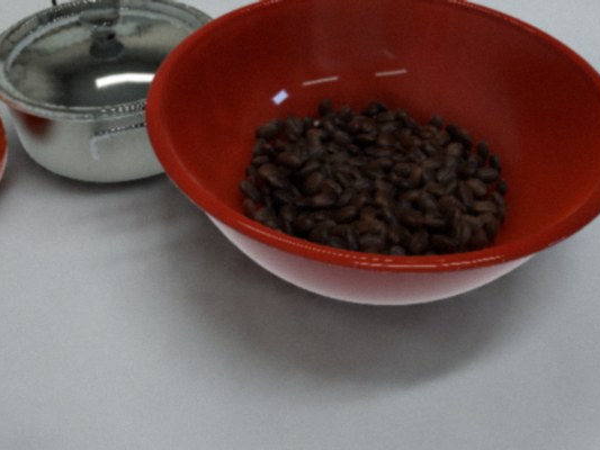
The beans at (354, 137) are at a depth of 271 millimetres.
The camera is separated from the silver low pot at (116, 152) by 260 millimetres.
From the look of it, the point at (379, 357) is 216 millimetres from the camera.
From the lens, the point at (154, 289) is about 235 millimetres away.
In camera coordinates, the point at (214, 133) has a depth of 257 millimetres.
The point at (64, 286) sits 235 millimetres from the camera.
